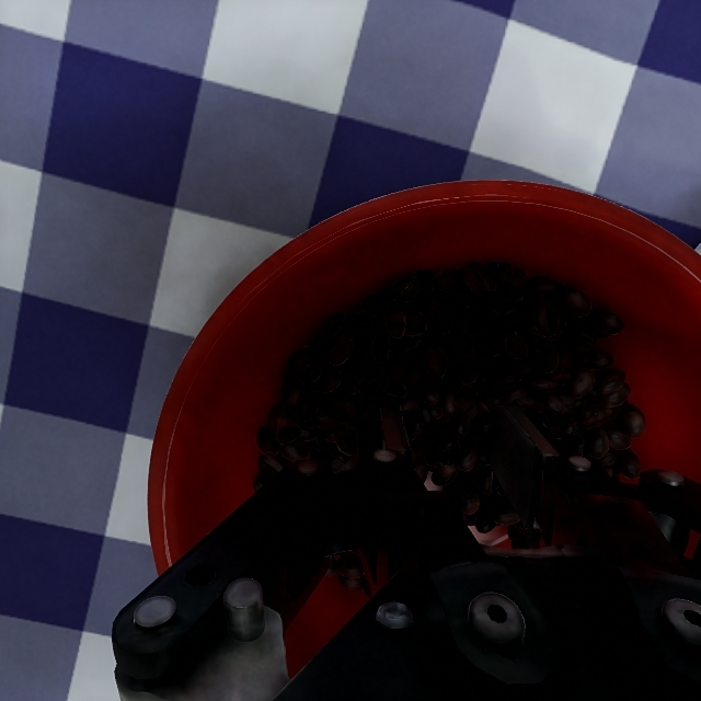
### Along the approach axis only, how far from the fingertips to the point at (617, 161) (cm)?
2 cm

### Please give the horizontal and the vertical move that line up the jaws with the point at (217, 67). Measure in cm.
left: 7 cm, up: 11 cm

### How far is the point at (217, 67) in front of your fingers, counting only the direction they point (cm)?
2 cm

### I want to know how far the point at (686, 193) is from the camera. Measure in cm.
17 cm

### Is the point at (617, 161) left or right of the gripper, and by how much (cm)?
right: 6 cm

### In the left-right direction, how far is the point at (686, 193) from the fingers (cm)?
right: 8 cm

